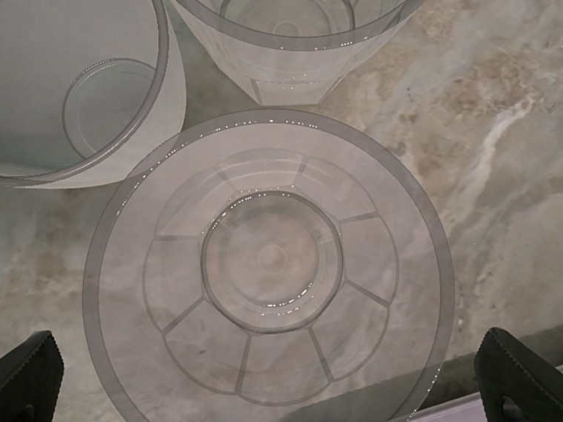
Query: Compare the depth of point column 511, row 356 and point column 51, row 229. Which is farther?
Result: point column 51, row 229
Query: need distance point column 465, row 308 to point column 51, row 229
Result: 179 mm
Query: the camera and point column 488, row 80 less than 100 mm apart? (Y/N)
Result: N
